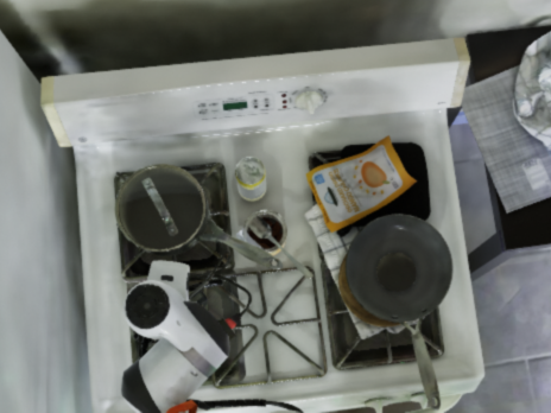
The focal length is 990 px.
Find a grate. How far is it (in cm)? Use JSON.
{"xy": [215, 382], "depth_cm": 187.8}
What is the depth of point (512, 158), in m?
2.195
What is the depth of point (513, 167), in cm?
219.0
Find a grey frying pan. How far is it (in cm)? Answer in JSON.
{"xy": [426, 261], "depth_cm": 191.8}
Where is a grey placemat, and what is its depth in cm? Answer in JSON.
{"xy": [488, 115], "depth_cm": 221.2}
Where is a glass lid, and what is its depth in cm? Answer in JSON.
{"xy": [156, 207], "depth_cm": 179.1}
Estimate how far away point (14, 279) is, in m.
1.524
